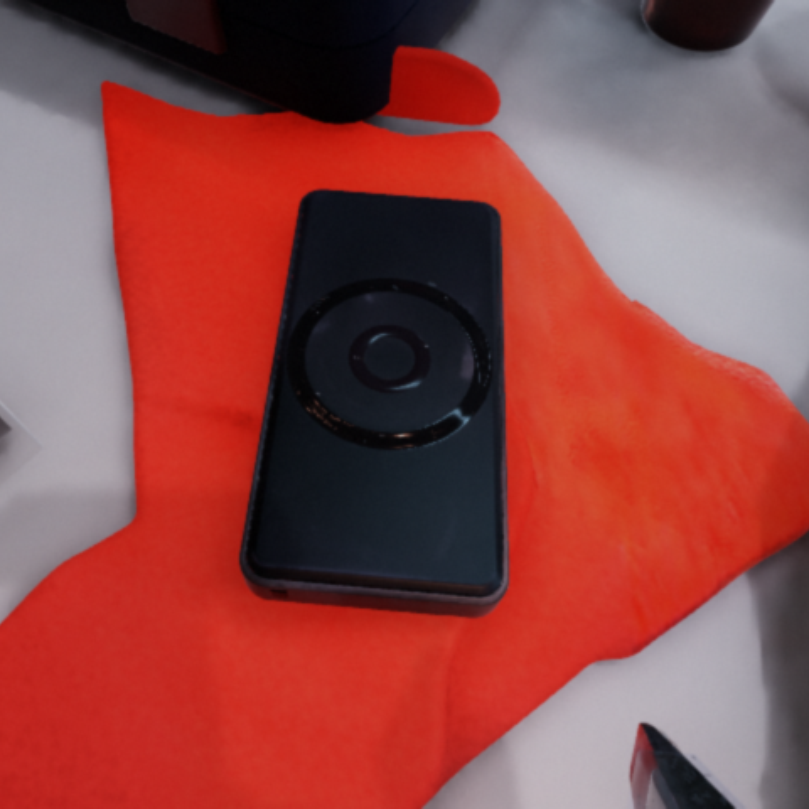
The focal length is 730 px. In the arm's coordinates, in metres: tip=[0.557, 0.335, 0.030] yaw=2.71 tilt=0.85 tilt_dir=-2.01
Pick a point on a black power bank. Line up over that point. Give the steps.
Black power bank: pixel (398, 440)
Going straight down, the gripper lands at: (331, 763)
Gap right in the picture ≈ 0.018 m
Gap up in the picture ≈ 0.081 m
Picture right, in the arm's axes = (cos(yaw), sin(yaw)) = (cos(2.71), sin(2.71)) = (-0.908, 0.418)
Picture up, in the arm's axes = (-sin(yaw), cos(yaw)) = (-0.418, -0.908)
Move = gap right × picture right + gap up × picture up = 0.018 × (-0.908, 0.418) + 0.081 × (-0.418, -0.908) = (-0.050, -0.066) m
New position = tip + move = (0.557, 0.335) + (-0.050, -0.066) = (0.507, 0.269) m
Distance to move = √((-0.050)² + (-0.066)²) = 0.083 m
Lined up already (within 0.02 m)? 0.083 ≥ 0.02, so no
